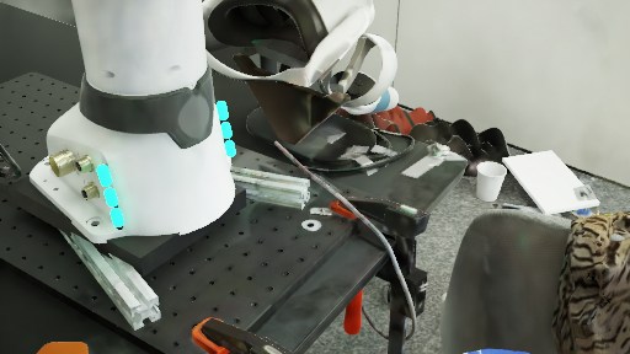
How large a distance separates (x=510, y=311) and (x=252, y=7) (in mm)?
475

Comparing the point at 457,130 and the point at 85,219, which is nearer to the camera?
the point at 85,219

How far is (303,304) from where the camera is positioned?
2.113 feet

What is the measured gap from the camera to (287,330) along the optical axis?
2.021 ft

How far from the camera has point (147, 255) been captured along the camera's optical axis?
2.045 feet

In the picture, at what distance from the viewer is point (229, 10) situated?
2.702 ft

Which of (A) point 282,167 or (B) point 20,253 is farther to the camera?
(A) point 282,167

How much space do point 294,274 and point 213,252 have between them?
8.8 cm

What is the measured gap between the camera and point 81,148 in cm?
64.0

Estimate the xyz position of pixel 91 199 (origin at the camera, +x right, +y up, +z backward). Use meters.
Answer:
(-0.218, -0.022, -0.674)

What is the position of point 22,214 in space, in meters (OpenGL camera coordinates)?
(-0.314, -0.040, -0.741)

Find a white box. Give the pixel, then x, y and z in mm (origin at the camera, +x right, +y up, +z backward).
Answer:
(545, 178), at (721, -6, -2156)

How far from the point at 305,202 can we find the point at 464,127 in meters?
1.69

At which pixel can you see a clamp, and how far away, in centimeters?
(409, 219), 69.3 centimeters

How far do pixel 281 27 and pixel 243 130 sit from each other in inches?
6.03

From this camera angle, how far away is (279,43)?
0.83 meters

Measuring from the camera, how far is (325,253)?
0.69m

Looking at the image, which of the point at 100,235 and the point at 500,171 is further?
the point at 500,171

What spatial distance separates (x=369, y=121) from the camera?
2338 mm
